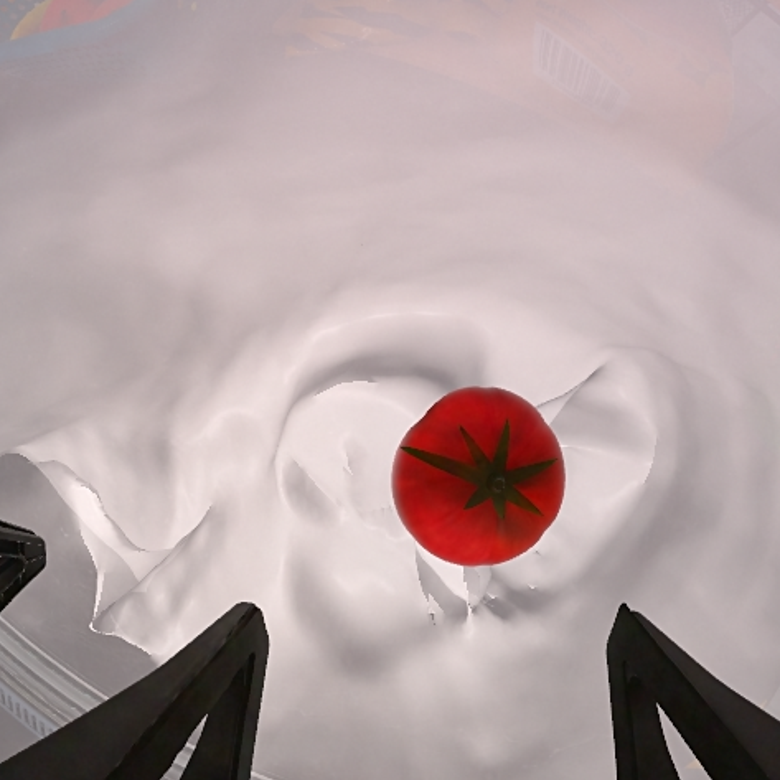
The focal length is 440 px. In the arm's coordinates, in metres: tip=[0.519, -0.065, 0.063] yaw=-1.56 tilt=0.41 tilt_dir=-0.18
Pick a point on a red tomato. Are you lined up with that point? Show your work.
Red tomato: at (462, 498)
Going straight down, the gripper lands at: (420, 536)
Offset right in the picture ≈ 0.014 m
Offset up in the picture ≈ 0.019 m
Picture right, in the arm's axes = (cos(yaw), sin(yaw)) = (cos(-1.56), sin(-1.56)) = (0.011, -1.000)
Picture up, in the arm's axes = (-sin(yaw), cos(yaw)) = (1.000, 0.011)
Move = offset right × picture right + offset up × picture up = 0.014 × (0.011, -1.000) + 0.019 × (1.000, 0.011) = (0.019, -0.014) m
Target = tip + move = (0.519, -0.065) + (0.019, -0.014) = (0.538, -0.079) m
Distance to move = √(0.019² + (-0.014)²) = 0.024 m
Lined up (within 0.02 m)? 0.024 ≥ 0.02, so no
